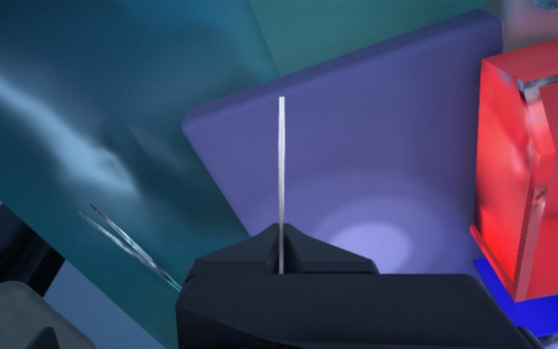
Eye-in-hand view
### Give me the depth of the thin straight rod located at [280, 149].
A. 137 mm
B. 269 mm
A

### What's the depth of pixel [530, 124] in this frame?
A. 178 mm
B. 124 mm
A

### Which is nearer to us in this shot, pixel [519, 290] or pixel [187, 344]?
A. pixel [519, 290]
B. pixel [187, 344]
B

### Tell me how far into the scene pixel [191, 295] sits, measured from the camera.
A. 78 mm
B. 353 mm
C. 166 mm
A

### How far is pixel [187, 344] away from the thin straight rod located at [280, 149]?
A. 49 mm
B. 78 mm
C. 31 mm
B

